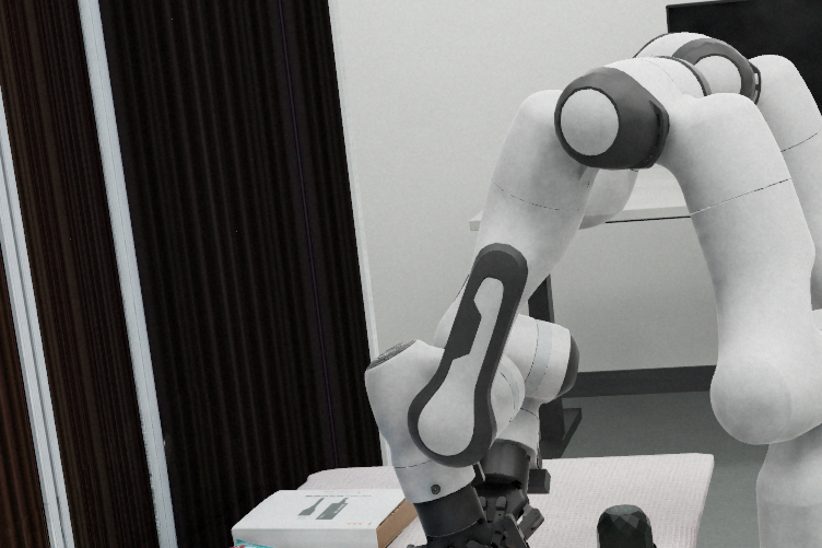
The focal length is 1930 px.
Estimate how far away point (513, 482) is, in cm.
242.4
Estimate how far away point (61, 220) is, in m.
2.69
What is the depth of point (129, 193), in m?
2.98
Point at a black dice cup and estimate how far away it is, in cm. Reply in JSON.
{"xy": [626, 531], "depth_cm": 245.9}
